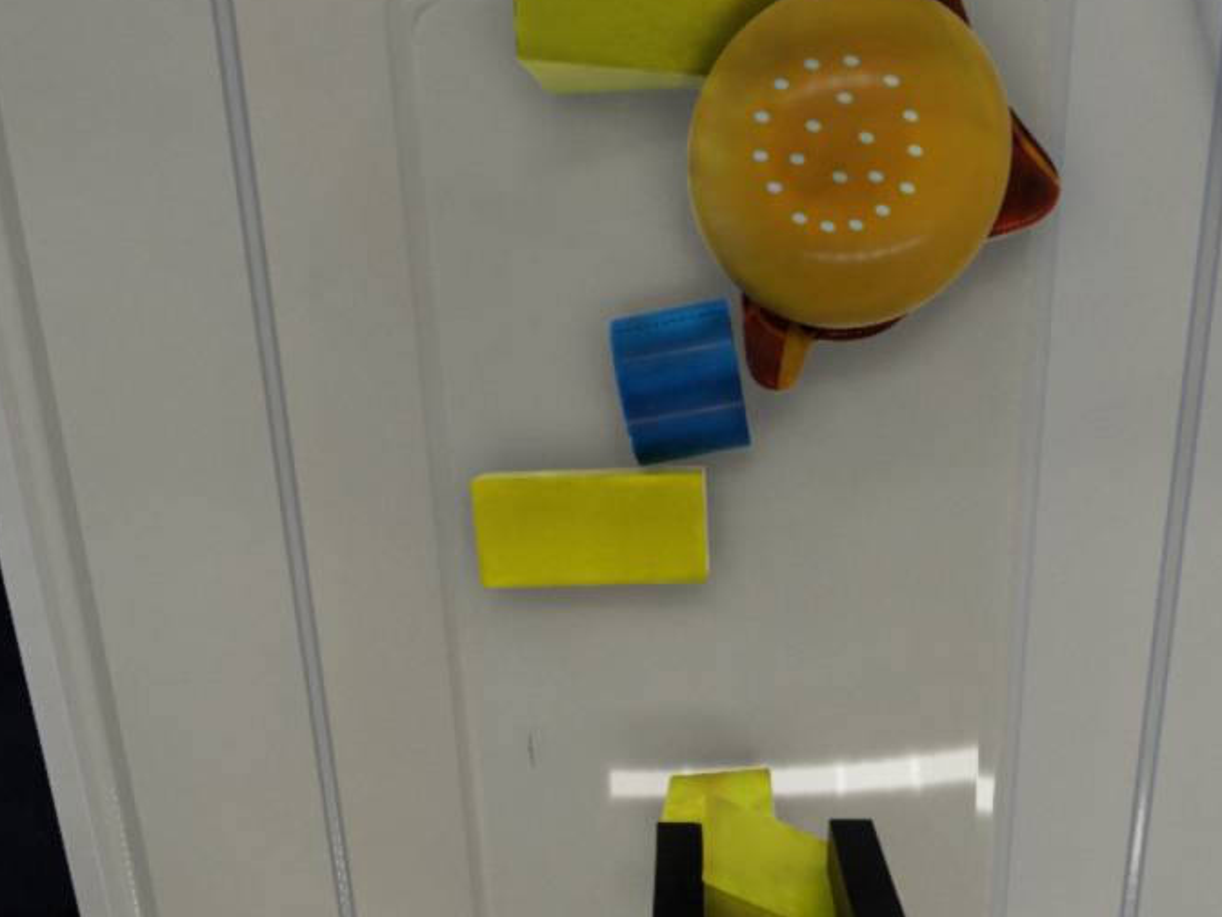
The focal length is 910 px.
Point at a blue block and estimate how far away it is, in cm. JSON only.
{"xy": [664, 413], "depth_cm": 22.2}
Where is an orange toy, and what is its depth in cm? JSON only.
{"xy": [833, 190], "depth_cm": 19.1}
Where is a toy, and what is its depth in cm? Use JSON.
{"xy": [790, 346], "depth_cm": 21.8}
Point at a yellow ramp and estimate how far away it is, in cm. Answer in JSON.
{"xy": [621, 33], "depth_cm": 19.8}
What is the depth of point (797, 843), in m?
0.160
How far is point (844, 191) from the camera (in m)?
0.191
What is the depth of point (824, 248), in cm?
19.6
